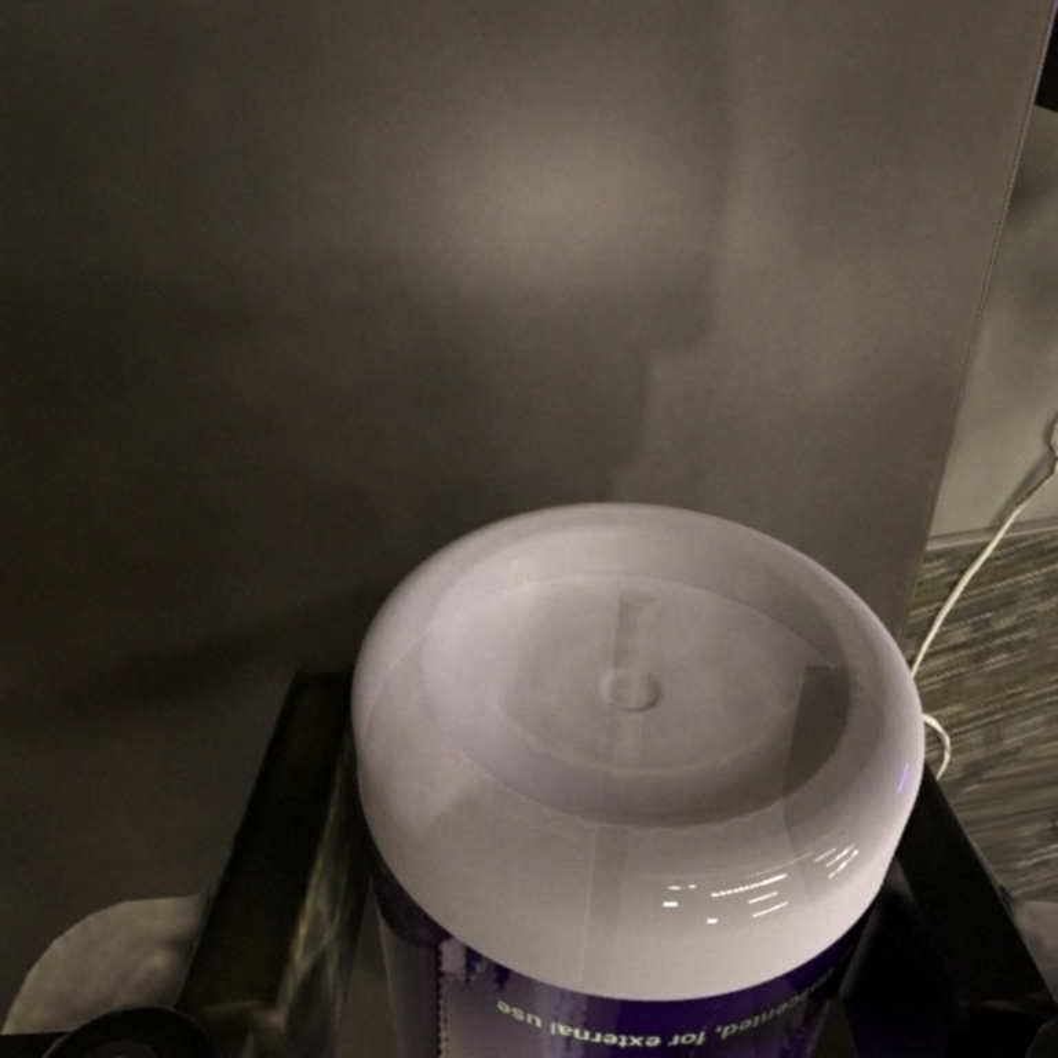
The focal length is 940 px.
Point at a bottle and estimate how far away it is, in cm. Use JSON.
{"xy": [627, 816], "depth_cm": 6.6}
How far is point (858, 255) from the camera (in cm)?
12.0
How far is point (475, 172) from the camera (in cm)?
10.6
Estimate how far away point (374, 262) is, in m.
0.109
